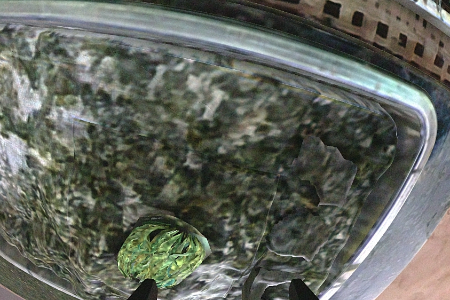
**right of the claw: the seaweed scrap near (308, 225)? Write 1 for yes and 0 for no.**
1

**What is the forward (approach-axis) distance from the jaw tips to the seaweed scrap near (308, 225), in cm? Tell me briefly.**
4.9 centimetres or so.

**How far must the jaws travel forward to reach the level of the spot at pixel (376, 5), in cm? Tell me briefly.**
About 10.2 centimetres.

